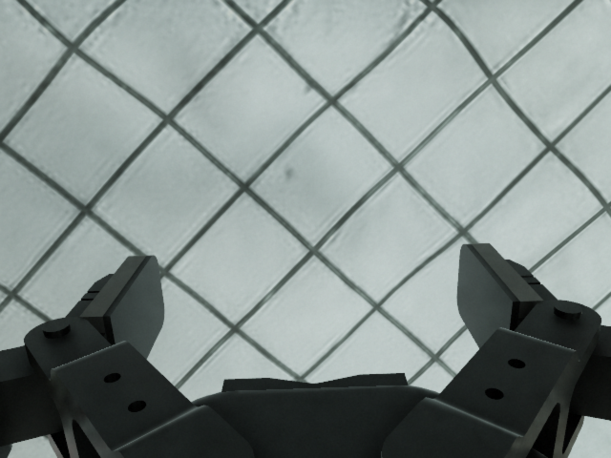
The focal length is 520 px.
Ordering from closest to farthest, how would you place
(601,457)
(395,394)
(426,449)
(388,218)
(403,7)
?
1. (426,449)
2. (395,394)
3. (403,7)
4. (388,218)
5. (601,457)

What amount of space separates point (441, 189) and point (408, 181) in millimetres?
14

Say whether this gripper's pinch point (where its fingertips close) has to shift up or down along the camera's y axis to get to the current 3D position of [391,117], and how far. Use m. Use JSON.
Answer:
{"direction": "up", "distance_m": 0.056}

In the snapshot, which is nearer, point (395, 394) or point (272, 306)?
point (395, 394)

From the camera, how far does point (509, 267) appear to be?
0.125 m

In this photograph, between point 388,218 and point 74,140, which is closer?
point 74,140

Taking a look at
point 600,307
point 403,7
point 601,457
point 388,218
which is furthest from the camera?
point 601,457

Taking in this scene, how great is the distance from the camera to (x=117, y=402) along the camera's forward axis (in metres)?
0.073

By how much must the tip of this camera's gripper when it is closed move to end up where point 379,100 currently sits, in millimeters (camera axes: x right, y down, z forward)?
(27, -61, 42)

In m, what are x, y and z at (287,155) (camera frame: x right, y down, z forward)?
(-0.007, -0.029, 0.202)

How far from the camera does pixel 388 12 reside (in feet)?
0.600

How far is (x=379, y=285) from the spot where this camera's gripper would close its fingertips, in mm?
74

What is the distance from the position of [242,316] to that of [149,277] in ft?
0.283

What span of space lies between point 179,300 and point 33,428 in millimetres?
116

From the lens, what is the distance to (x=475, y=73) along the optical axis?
196mm

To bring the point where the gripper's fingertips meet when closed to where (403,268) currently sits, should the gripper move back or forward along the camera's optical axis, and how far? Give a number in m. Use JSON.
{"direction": "forward", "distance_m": 0.065}

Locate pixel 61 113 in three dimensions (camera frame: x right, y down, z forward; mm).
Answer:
(-88, -42, 186)

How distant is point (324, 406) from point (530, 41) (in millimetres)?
170

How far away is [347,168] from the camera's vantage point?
0.206 m

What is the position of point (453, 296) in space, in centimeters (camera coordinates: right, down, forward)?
(6.5, 2.9, 22.7)

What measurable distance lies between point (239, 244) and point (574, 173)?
0.139m

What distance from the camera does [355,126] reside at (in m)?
0.201

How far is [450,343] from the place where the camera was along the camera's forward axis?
0.768 ft

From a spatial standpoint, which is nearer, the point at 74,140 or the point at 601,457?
the point at 74,140

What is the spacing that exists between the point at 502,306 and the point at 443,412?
0.057 metres

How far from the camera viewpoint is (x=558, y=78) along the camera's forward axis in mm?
200

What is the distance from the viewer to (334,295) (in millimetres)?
219
